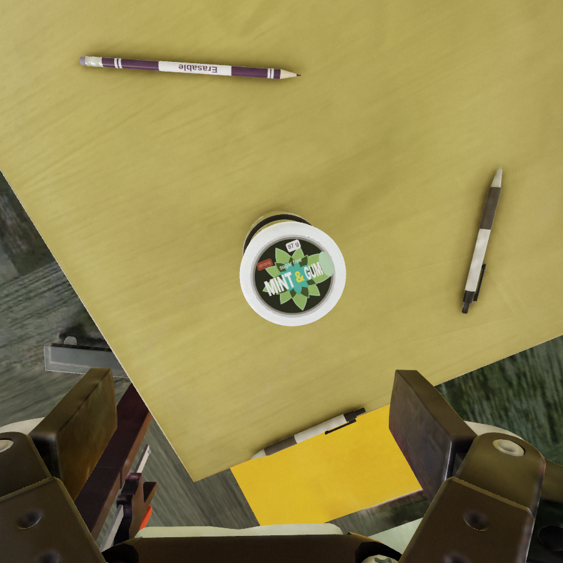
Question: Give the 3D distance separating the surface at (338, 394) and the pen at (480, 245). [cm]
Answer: about 20.6 cm

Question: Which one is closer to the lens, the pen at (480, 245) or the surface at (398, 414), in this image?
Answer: the surface at (398, 414)

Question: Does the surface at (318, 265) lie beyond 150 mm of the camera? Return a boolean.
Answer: true

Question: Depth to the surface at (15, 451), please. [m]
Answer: about 0.067 m

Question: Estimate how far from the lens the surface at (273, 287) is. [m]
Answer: about 0.220 m

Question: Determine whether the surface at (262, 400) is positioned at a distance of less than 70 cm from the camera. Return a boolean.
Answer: true

